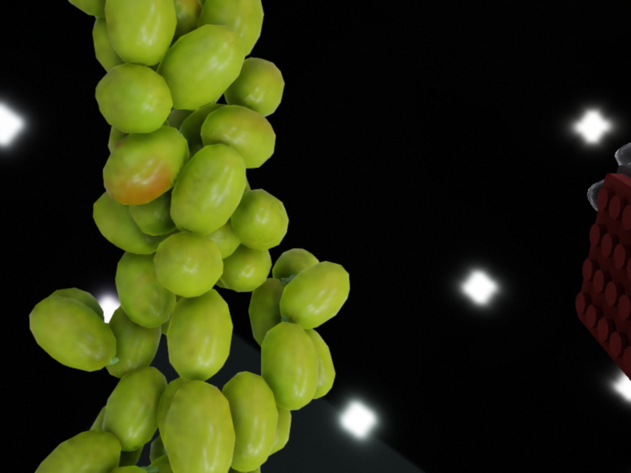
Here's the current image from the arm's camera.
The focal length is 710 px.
Operator: How far away does the point at (128, 9) sit from the point where this was shot? Reply in plain English.
Robot: Close to 19.8 cm.
Operator: How far away from the viewer does the point at (623, 253) sit? Reply in plain English.
Robot: Around 8.7 cm.
Operator: From this vantage point, how far off is the point at (319, 287)? Reply in plain English.
Robot: It's roughly 25.4 cm from the lens.
Operator: What distance is the point at (157, 42) from the camera at? Reply in plain English.
Robot: Roughly 20.2 cm.
Operator: How far back from the lens is the point at (133, 306)? Reply in plain English.
Robot: Maybe 24.0 cm.
Operator: Could you tell me how far apart the point at (128, 9) and the point at (149, 427) really are? Reply in plain English.
Robot: About 13.4 cm, straight-line.
Operator: Say the depth of the point at (149, 427). Reply in plain English.
Robot: It's about 23.6 cm away.
